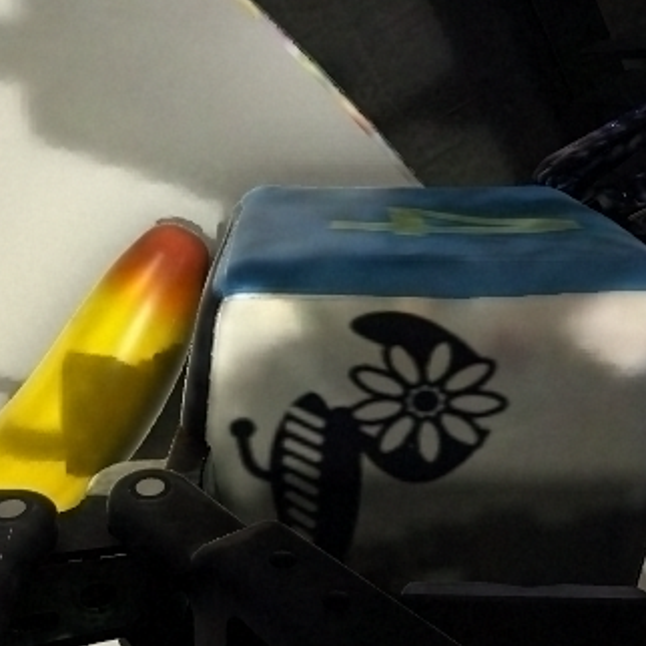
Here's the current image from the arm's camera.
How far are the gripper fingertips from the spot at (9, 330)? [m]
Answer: 0.11 meters, roughly.
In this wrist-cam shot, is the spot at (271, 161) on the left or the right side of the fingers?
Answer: Pretty sure it's left.
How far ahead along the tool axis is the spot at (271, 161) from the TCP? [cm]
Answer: The spot at (271, 161): 4 centimeters.
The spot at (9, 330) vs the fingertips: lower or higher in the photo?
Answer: The spot at (9, 330) is higher in the photo.
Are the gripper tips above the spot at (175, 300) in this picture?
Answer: No.
